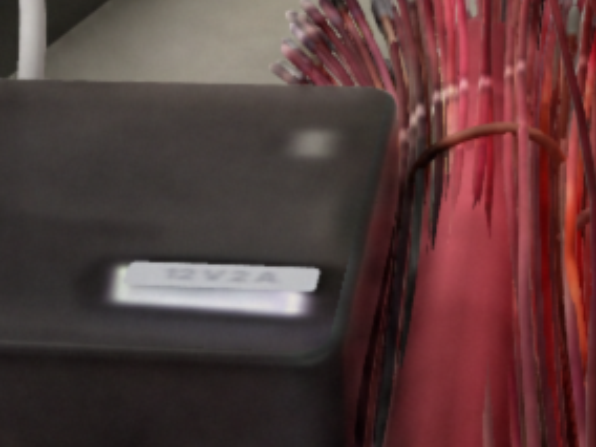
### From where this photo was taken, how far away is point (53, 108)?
300 mm

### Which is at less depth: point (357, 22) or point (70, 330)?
point (70, 330)

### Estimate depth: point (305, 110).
296 mm

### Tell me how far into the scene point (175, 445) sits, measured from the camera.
245 mm

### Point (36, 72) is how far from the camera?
317 mm

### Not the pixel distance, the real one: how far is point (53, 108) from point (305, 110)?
39 mm

